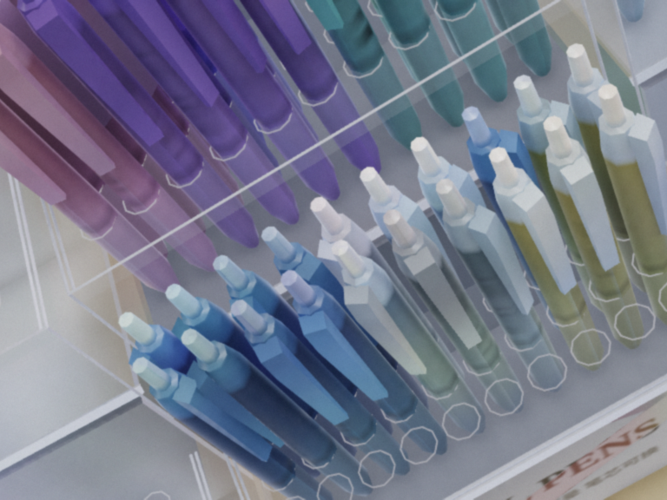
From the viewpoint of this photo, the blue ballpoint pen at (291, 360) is 11.8 inches away.
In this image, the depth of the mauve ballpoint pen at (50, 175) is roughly 11.8 inches.
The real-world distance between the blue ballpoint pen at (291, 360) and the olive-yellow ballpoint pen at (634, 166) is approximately 4.3 inches.
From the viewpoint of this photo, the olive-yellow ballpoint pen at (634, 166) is 11.6 inches away.
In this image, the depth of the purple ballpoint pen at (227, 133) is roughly 12.3 inches.
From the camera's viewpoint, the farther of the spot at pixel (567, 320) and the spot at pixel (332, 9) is the spot at pixel (567, 320).
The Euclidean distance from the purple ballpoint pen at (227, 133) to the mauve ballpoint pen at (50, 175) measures 2.1 inches.
